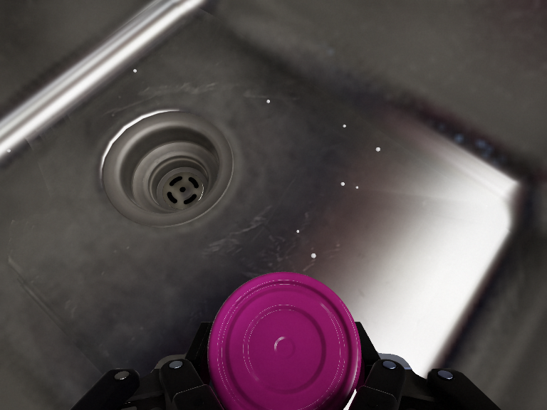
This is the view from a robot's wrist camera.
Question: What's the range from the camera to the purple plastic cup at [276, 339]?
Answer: 12.9 centimetres.

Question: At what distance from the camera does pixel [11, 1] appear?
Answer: 24.6 centimetres.

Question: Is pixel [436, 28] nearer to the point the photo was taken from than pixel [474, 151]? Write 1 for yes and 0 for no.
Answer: 1

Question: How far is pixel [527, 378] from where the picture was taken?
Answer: 19.3 centimetres.

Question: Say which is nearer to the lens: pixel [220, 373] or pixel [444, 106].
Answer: Pixel [220, 373].

